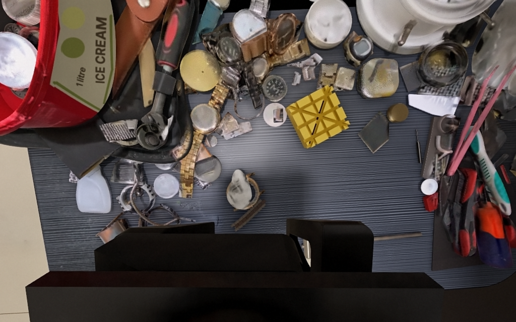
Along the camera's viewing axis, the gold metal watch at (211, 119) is 8.3 inches out.
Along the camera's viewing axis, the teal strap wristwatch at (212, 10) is 8.1 inches out.
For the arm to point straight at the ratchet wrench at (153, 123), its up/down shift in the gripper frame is 3.3 inches up.
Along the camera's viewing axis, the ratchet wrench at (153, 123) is 7.5 inches out.
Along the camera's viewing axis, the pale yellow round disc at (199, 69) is 7.9 inches out.
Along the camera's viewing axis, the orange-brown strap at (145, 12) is 7.1 inches out.
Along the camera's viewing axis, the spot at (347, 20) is 8.0 inches out.
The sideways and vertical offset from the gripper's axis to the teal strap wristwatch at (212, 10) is 1.6 inches left and 8.0 inches up.
